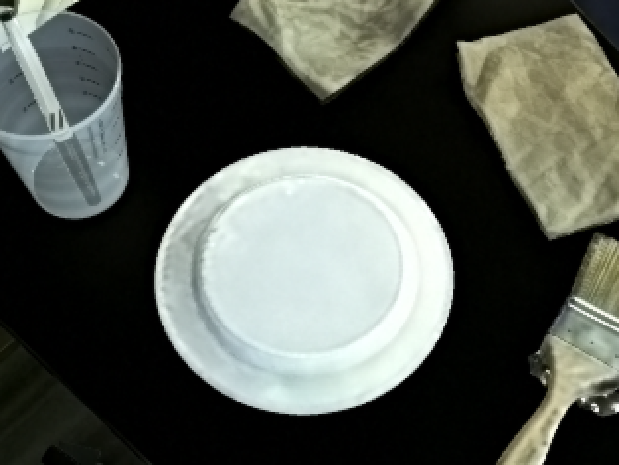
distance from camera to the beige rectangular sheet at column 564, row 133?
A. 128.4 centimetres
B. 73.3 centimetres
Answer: B. 73.3 centimetres
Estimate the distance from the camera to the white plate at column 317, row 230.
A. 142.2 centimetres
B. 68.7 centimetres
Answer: B. 68.7 centimetres
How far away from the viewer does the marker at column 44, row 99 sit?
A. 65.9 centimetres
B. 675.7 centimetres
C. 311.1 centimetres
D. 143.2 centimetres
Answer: A. 65.9 centimetres
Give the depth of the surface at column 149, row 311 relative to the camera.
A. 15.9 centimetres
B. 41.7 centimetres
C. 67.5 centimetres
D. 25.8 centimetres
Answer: C. 67.5 centimetres
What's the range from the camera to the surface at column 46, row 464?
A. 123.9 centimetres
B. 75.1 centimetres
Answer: A. 123.9 centimetres
